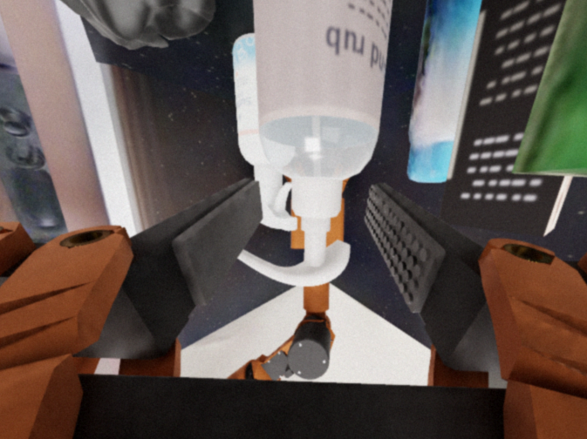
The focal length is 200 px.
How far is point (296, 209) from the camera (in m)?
0.112
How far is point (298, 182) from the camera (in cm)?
10.7
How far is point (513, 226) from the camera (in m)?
0.101
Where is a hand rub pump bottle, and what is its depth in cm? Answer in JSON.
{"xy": [331, 46], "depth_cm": 7.4}
